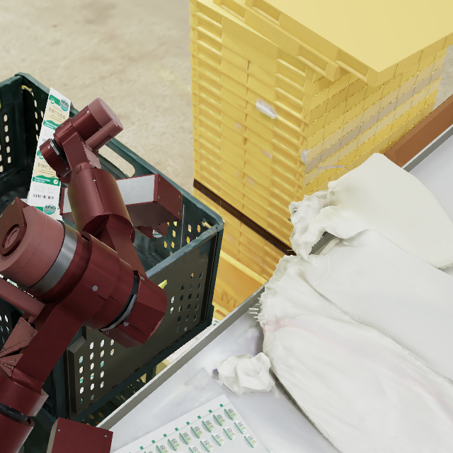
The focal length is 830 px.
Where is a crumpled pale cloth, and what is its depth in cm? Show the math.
Location: (260, 373)
Edge pixels: (218, 375), (273, 371)
Span in pixels = √((273 - 218)² + (375 - 371)²) = 55 px
Real span ≈ 9.0 cm
Depth = focal length · real span / span in pixels = 830 · 9.0 / 55 = 135.8 cm
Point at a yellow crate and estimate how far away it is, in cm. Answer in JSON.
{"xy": [216, 15], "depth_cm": 198.9}
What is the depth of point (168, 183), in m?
1.195
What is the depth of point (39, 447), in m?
2.130
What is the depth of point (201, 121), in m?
2.271
